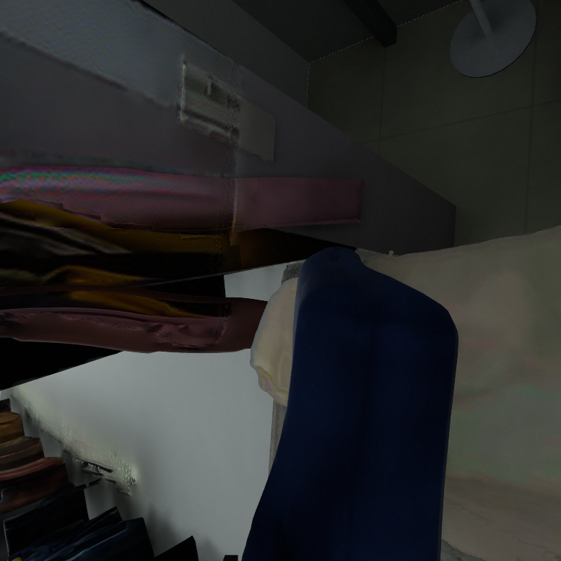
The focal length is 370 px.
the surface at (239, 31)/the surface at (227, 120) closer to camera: The surface at (227, 120).
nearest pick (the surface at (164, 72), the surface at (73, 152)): The surface at (73, 152).
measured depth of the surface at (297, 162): 0.722 meters.
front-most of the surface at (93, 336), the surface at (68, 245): The surface at (68, 245).
